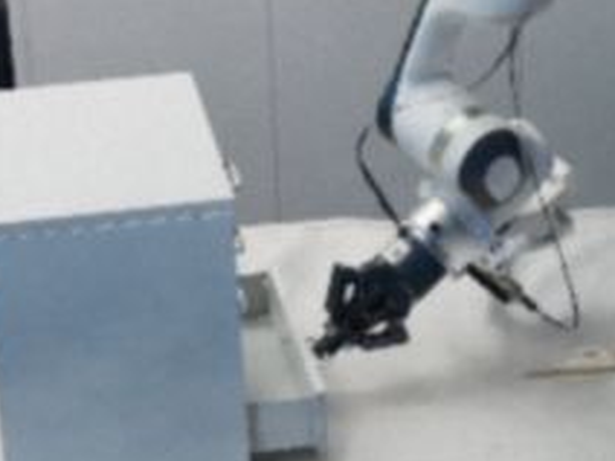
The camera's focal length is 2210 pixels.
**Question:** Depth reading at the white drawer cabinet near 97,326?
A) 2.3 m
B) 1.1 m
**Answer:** A

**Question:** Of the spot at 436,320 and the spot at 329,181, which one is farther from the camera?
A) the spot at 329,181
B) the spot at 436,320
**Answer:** A

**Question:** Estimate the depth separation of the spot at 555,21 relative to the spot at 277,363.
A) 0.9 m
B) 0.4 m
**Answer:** A

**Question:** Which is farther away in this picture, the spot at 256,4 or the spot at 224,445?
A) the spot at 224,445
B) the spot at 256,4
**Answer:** B

